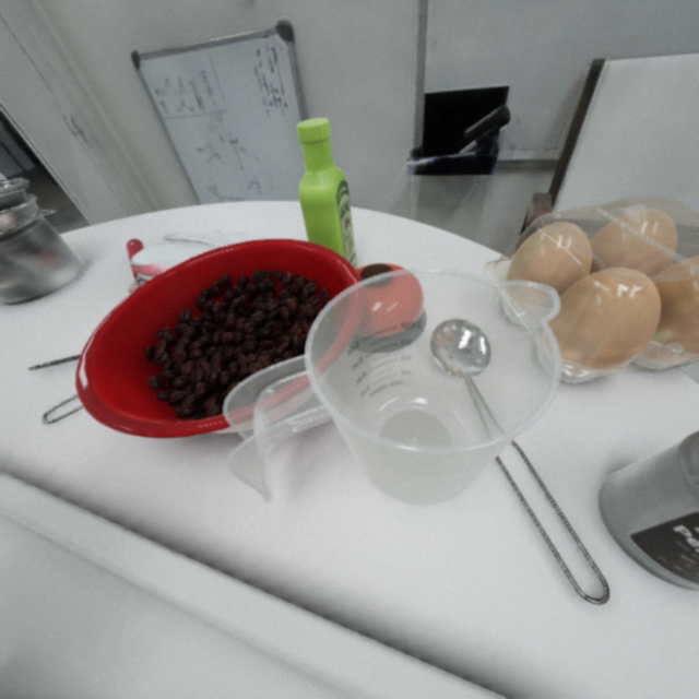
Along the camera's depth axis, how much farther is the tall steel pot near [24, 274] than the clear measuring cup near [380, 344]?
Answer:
approx. 14.7 cm
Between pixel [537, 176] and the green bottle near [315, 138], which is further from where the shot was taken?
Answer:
pixel [537, 176]
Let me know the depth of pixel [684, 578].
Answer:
approx. 10.8 cm
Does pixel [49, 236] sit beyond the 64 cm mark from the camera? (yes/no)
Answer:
no
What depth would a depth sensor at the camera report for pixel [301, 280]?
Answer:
approx. 22.1 cm
